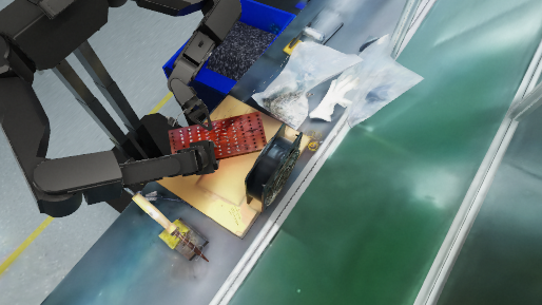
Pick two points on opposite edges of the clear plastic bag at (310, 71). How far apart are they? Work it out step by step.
Physical span ~ 32.0 cm
Edges: (272, 113), (333, 48)
Apparent span = sqrt((333 - 272)**2 + (113 - 48)**2) = 89 px
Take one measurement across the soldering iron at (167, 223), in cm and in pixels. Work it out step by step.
Physical span ~ 28.2 cm
Edges: (135, 195), (208, 260)
Apparent span = sqrt((208 - 135)**2 + (260 - 195)**2) = 98 px
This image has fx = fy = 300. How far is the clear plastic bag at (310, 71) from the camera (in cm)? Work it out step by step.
Depth = focal length * physical span / apparent span = 300 * 32.0 / 89 = 107.9 cm
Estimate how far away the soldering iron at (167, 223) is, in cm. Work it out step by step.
Depth = focal length * physical span / apparent span = 300 * 28.2 / 98 = 86.3 cm
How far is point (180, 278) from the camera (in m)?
0.896
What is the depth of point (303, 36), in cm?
126.7
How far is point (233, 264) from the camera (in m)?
0.899
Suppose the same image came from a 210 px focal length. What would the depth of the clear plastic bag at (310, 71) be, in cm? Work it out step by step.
Depth = focal length * physical span / apparent span = 210 * 32.0 / 89 = 75.5 cm
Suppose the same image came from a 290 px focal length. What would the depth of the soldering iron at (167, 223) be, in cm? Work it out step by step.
Depth = focal length * physical span / apparent span = 290 * 28.2 / 98 = 83.4 cm
